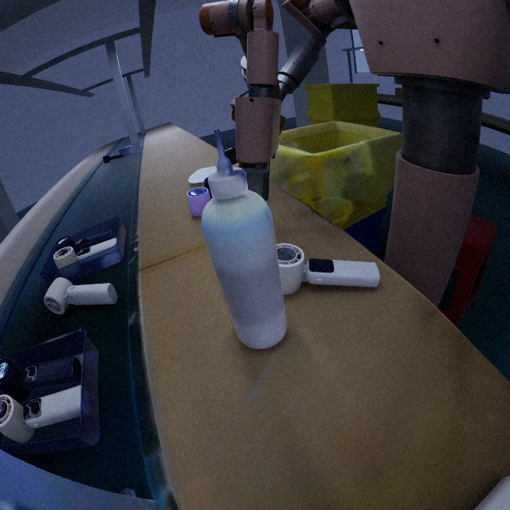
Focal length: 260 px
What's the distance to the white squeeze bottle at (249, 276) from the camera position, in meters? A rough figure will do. 0.23m
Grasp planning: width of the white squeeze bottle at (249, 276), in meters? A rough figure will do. 0.06m
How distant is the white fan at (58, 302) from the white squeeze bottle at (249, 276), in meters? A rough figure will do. 0.39m
